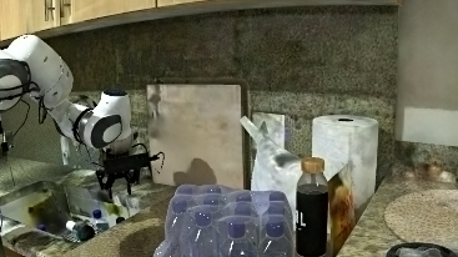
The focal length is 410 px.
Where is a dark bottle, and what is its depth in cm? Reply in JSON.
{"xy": [306, 243], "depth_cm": 92.1}
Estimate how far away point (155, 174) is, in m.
1.451
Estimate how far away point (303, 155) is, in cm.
121.8
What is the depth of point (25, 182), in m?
1.494
